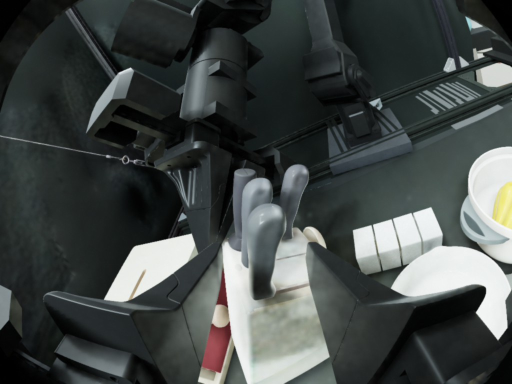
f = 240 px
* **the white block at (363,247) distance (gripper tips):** 5.8 in.
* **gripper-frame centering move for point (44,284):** Left 11.8 in, down 5.2 in.
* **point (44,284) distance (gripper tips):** 13.2 in.
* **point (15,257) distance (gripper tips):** 13.6 in.
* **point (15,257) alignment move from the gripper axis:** Left 12.9 in, down 3.3 in.
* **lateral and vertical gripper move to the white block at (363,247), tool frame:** Right 4.0 in, down 2.3 in.
